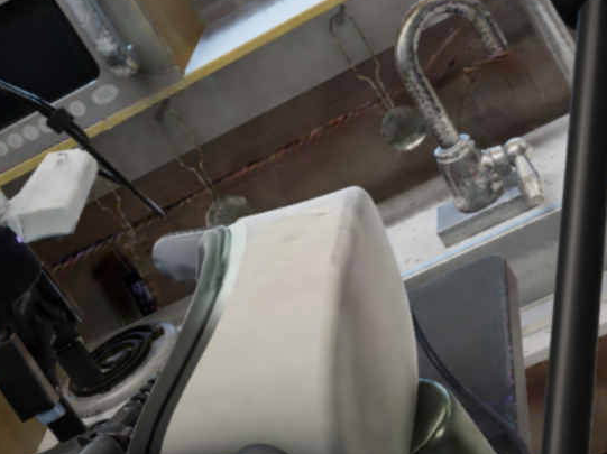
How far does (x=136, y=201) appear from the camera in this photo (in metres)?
1.435

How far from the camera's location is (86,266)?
147.4 centimetres

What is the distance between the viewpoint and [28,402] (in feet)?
3.317

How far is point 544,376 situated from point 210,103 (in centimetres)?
46.9

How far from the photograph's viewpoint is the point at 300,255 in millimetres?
602

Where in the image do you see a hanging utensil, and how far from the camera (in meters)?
(398, 123), 1.311 meters

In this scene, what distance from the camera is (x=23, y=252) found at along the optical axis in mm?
1039

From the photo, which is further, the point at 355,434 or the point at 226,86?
the point at 226,86

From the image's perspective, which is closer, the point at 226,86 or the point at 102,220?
the point at 226,86

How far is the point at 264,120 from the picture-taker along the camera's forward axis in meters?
1.383

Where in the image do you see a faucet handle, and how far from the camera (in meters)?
(507, 158), 1.226 meters

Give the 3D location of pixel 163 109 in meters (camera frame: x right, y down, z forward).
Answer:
(-0.131, -0.110, 1.329)

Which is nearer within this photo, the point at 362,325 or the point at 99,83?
the point at 362,325

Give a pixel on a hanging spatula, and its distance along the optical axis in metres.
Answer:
[145, 266], 1.395 metres

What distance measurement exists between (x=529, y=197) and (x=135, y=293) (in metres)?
0.478

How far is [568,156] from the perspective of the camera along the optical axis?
51.6cm

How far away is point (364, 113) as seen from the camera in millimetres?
1371

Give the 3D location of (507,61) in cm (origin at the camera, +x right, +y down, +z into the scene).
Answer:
(19.0, -15.5, 133.5)

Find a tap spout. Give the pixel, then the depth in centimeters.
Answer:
(480, 19), 121.3 centimeters

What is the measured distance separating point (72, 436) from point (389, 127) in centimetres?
43.7

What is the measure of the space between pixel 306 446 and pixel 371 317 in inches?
3.02
